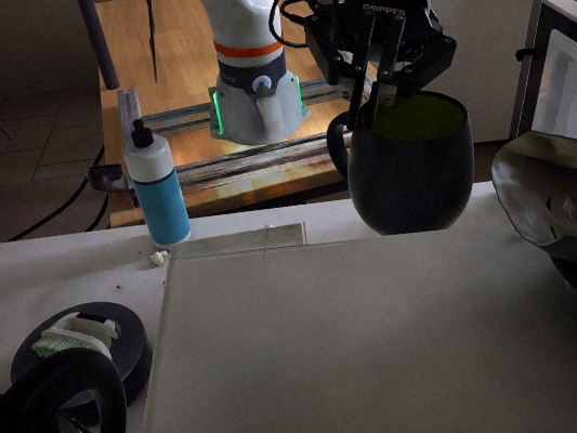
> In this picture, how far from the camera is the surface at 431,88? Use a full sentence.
In camera coordinates, the surface at 431,88 has a depth of 206.2 centimeters.
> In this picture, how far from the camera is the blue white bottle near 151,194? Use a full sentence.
In camera coordinates, the blue white bottle near 151,194 has a depth of 80.5 centimeters.
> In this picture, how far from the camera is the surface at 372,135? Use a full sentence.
In camera coordinates, the surface at 372,135 has a depth of 42.6 centimeters.
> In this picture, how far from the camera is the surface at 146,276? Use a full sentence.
In camera coordinates, the surface at 146,276 has a depth of 84.3 centimeters.
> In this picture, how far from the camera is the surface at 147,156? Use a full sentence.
In camera coordinates, the surface at 147,156 has a depth of 76.9 centimeters.
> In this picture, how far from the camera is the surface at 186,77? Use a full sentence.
In camera coordinates, the surface at 186,77 has a depth of 134.1 centimeters.
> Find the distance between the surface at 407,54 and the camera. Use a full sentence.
Measured from the camera, the surface at 407,54 is 47.7 centimeters away.
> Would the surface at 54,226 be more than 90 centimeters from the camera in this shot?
yes
